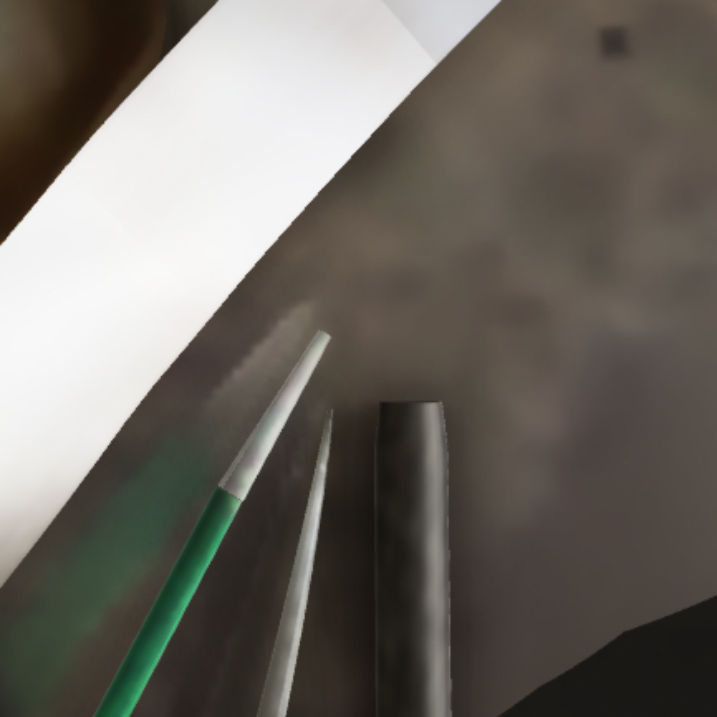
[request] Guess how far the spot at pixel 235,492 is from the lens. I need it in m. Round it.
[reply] 0.12
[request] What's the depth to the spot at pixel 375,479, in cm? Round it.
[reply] 12
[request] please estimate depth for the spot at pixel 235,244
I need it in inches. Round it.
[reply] 4
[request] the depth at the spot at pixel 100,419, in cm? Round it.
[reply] 9
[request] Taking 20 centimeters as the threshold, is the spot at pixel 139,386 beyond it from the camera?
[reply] No.
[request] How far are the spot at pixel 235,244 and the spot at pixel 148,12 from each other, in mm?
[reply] 42
